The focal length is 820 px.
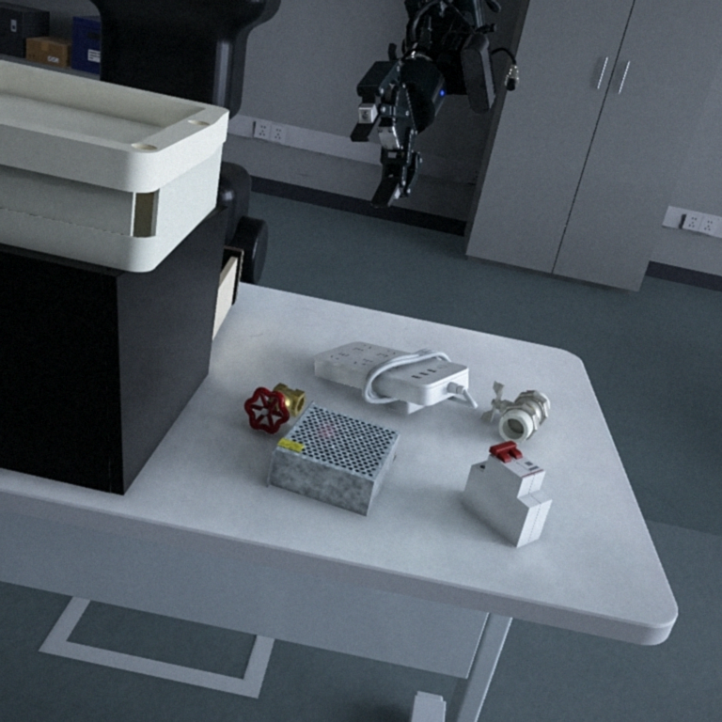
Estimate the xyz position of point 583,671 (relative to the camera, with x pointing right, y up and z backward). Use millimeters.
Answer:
(461, -645, -1692)

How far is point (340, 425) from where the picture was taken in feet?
2.728

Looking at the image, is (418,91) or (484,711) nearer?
(418,91)

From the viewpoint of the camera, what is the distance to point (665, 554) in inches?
84.18

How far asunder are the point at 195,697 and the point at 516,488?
3.131 feet

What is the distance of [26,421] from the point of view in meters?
0.705

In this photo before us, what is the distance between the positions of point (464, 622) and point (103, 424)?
57.7 centimetres

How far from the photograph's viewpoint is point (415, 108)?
0.928 metres

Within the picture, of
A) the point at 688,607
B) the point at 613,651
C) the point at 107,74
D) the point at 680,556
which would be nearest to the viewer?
the point at 107,74

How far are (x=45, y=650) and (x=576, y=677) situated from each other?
3.417 ft

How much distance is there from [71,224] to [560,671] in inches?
56.25

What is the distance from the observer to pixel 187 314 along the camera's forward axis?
2.733 ft

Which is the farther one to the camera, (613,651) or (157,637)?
(613,651)

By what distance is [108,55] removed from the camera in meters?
1.276

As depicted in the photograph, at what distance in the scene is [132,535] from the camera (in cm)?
71.3

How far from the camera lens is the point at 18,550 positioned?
1.069 m

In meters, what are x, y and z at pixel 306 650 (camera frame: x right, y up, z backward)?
(-0.106, -0.568, -1.603)
